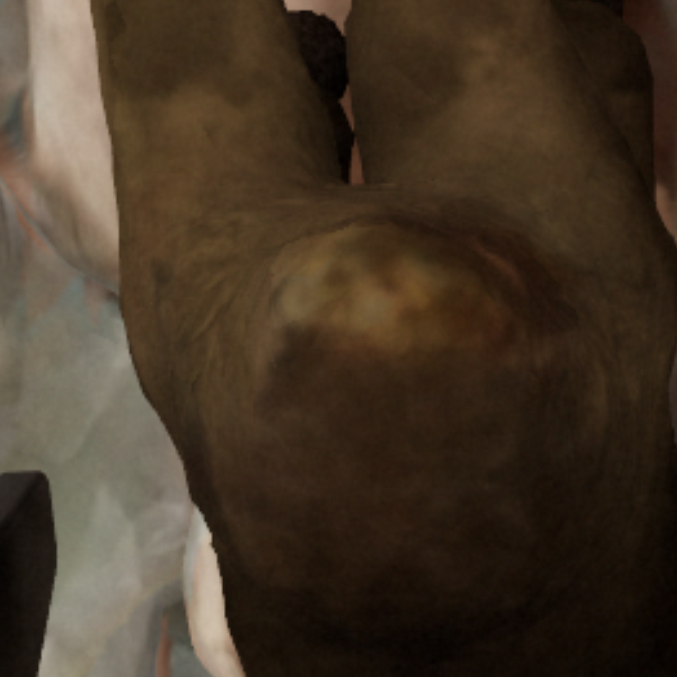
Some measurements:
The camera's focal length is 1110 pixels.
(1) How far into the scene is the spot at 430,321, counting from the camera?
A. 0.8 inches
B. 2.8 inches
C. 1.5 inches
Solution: B. 2.8 inches
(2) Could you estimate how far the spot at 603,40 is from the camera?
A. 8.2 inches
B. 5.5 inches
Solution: B. 5.5 inches
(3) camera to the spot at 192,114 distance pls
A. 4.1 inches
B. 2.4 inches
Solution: A. 4.1 inches
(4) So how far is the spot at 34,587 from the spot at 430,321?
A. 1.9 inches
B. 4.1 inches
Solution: A. 1.9 inches
